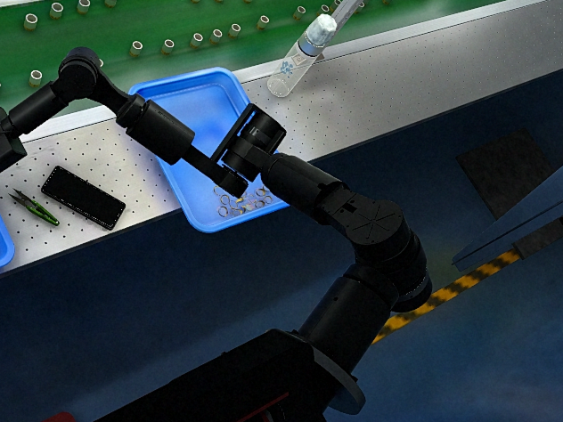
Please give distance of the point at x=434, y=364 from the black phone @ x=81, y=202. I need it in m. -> 1.59m
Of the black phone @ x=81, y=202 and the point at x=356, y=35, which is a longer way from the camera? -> the point at x=356, y=35
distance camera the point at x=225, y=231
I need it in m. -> 2.48m
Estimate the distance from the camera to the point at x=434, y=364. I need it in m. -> 2.63m
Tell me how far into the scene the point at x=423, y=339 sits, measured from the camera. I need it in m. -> 2.66m
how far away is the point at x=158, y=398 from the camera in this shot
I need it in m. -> 0.81m
